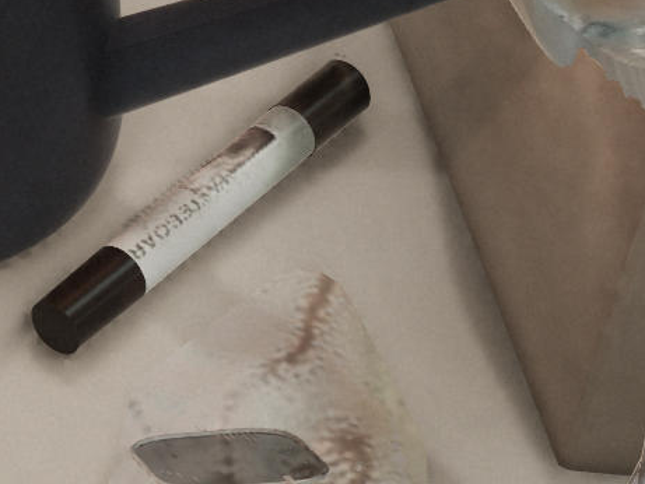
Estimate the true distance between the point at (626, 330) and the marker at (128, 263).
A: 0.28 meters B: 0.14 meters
B: 0.14 meters
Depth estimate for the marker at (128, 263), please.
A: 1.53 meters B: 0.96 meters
A: 1.53 meters
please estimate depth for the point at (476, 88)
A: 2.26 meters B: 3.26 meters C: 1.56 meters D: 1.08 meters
C: 1.56 meters
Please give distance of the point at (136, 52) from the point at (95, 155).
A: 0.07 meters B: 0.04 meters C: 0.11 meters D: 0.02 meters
B: 0.04 meters
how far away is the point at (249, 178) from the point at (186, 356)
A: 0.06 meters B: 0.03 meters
A: 0.06 meters
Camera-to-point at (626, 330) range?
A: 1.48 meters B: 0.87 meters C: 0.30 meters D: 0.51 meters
A: 1.48 meters
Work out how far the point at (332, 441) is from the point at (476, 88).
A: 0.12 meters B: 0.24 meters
A: 0.12 meters
